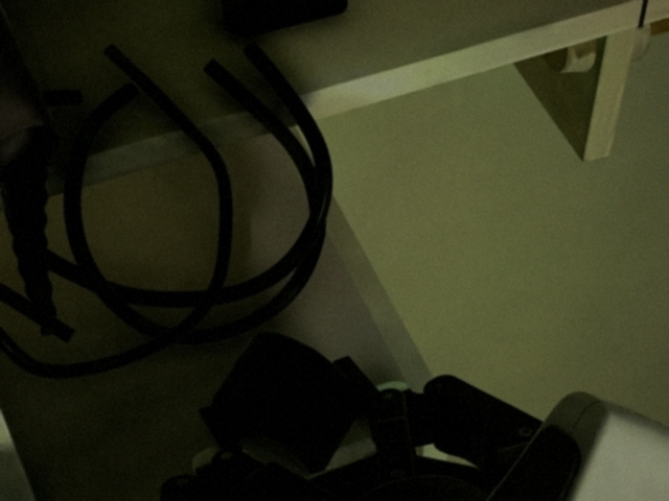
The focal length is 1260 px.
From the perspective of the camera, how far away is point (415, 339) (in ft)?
4.132

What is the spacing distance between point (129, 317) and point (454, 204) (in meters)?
0.610

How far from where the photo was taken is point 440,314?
49.02 inches

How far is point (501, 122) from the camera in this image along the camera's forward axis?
108.1 cm

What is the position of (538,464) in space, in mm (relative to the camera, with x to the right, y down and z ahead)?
(51, 54, 314)

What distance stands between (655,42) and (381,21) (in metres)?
0.538

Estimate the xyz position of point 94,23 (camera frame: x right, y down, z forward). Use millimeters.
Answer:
(-117, -111, 614)

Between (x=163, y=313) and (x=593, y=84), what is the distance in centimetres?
27.8

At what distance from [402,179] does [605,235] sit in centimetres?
27.5

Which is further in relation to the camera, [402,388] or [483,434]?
[402,388]

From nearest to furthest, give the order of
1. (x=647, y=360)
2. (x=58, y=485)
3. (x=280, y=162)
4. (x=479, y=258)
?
1. (x=58, y=485)
2. (x=280, y=162)
3. (x=479, y=258)
4. (x=647, y=360)

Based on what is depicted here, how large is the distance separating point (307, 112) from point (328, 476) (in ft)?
0.627

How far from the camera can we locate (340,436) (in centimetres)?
48.0

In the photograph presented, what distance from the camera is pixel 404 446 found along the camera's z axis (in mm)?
426

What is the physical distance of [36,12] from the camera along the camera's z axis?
62.1 centimetres

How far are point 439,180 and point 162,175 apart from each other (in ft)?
1.545

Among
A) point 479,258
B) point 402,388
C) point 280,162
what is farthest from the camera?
point 479,258

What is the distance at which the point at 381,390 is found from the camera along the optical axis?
46.9 centimetres

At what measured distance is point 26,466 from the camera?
0.553 m

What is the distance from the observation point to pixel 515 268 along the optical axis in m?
1.238

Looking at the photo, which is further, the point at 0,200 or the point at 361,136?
the point at 361,136

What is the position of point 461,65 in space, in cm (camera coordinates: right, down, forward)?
(6.1, -8.9, 60.4)

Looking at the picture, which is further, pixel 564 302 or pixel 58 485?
pixel 564 302
